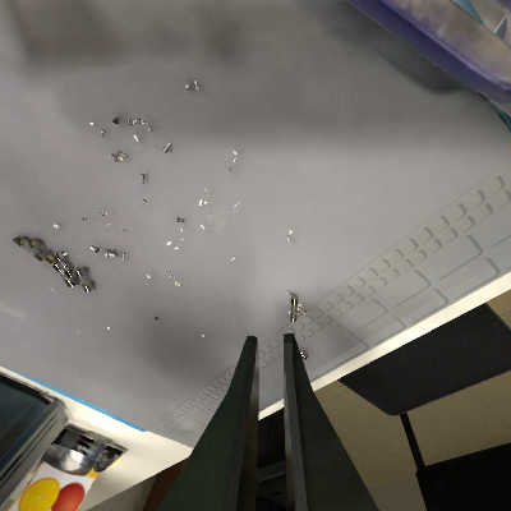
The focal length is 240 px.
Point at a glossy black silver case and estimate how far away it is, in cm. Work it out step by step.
Location: (90, 449)
Edges: (73, 475), (94, 433)
Span in the image = √((94 − 73)² + (475 − 433)²) = 47 px
Real span ≈ 5.8 cm
Distance from the camera = focal length × real span / span in the image = 240 × 5.8 / 47 = 29.6 cm
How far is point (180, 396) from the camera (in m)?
0.24
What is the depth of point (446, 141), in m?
0.11
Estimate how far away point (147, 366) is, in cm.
22.4
